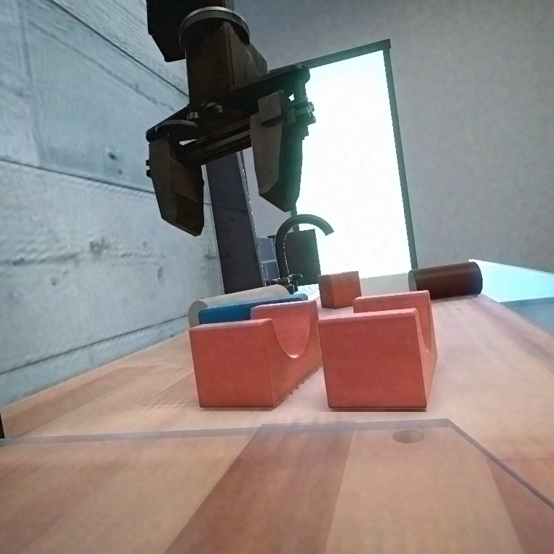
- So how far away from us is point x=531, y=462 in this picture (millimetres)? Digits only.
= 93
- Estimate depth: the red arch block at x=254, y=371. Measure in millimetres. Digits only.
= 150
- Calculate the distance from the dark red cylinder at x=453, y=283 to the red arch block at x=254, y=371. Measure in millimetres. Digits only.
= 245
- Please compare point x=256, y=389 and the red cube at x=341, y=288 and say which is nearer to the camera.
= point x=256, y=389
